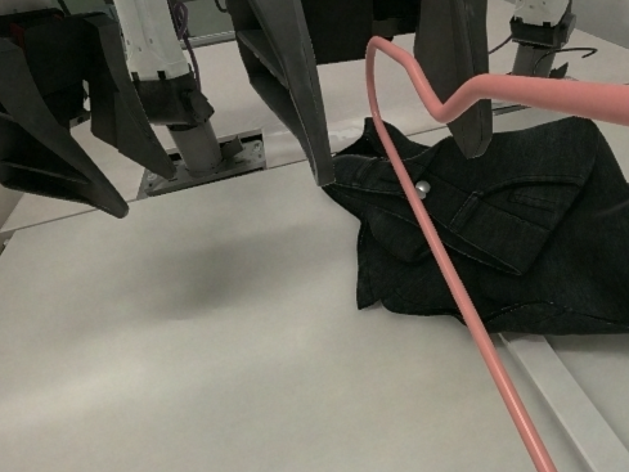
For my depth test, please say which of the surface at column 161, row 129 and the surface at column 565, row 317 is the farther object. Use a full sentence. As for the surface at column 161, row 129 and the surface at column 565, row 317, the farther away is the surface at column 161, row 129.
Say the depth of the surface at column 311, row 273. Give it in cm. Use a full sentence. From where the picture was taken, the surface at column 311, row 273 is about 43.0 centimetres away.
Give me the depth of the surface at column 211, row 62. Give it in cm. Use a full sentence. The surface at column 211, row 62 lies at roughly 92.7 centimetres from the camera.
